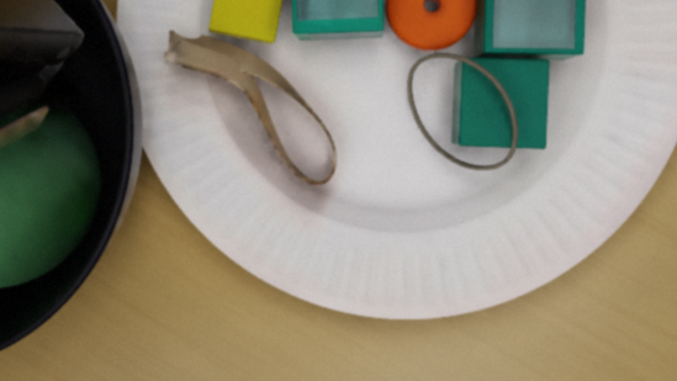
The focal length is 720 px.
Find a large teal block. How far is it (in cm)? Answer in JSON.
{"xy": [550, 1], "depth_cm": 26.4}
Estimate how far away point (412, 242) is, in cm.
28.5
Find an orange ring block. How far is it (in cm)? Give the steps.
Position in the image: (448, 31)
Edges: (385, 5), (476, 5)
Span in the image = 476 - 385 = 91 px
Actual span ≈ 3.6 cm
Distance = focal length × actual span / span in the image = 720 × 3.6 / 91 = 28.5 cm
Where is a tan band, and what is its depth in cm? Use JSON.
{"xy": [196, 54], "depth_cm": 28.6}
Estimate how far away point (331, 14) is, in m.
0.274
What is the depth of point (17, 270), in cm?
25.3
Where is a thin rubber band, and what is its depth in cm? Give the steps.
Position in the image: (416, 115)
Edges: (434, 53), (492, 168)
Span in the image = √((492 - 434)² + (168 - 53)²) = 129 px
Actual span ≈ 5.0 cm
Distance = focal length × actual span / span in the image = 720 × 5.0 / 129 = 27.9 cm
